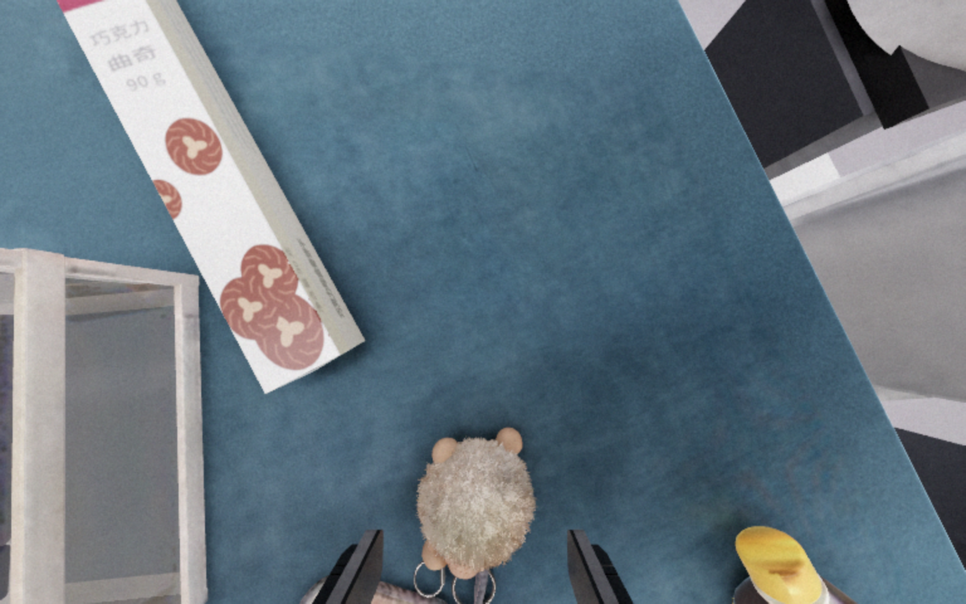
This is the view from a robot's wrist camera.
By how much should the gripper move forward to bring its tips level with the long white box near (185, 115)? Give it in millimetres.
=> 8 mm
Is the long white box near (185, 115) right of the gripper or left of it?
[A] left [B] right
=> A
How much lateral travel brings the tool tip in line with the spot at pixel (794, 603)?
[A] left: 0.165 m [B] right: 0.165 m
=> B
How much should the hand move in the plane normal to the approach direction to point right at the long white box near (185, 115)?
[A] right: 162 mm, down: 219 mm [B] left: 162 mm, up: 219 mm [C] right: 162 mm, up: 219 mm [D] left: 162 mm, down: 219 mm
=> B
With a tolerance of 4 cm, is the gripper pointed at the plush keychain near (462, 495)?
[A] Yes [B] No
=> A
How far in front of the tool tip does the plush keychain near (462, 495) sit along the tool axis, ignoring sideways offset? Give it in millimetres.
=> 7 mm
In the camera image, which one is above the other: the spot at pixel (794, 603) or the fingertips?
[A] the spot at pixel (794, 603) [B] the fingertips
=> B
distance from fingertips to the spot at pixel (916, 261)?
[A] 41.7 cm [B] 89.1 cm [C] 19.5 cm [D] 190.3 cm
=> A
